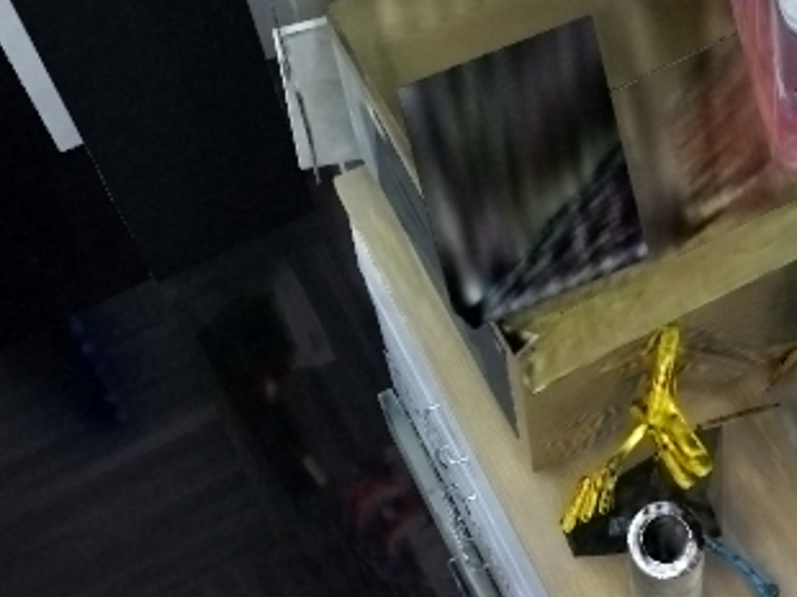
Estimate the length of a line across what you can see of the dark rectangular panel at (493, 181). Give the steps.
Physical size ≈ 25.5 cm
Endpoints: (424, 199), (621, 149)
Apparent size = √((621 - 424)² + (199 - 149)²) = 203 px
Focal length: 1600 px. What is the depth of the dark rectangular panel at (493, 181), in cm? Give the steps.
Distance from the camera = focal length · physical size / apparent size = 1600 · 25.5 / 203 = 201.0 cm
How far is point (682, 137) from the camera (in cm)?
200.5
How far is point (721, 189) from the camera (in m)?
1.957
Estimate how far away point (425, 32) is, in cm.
214.7
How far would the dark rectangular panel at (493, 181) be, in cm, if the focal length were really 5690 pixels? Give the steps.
Distance from the camera = focal length · physical size / apparent size = 5690 · 25.5 / 203 = 714.8 cm
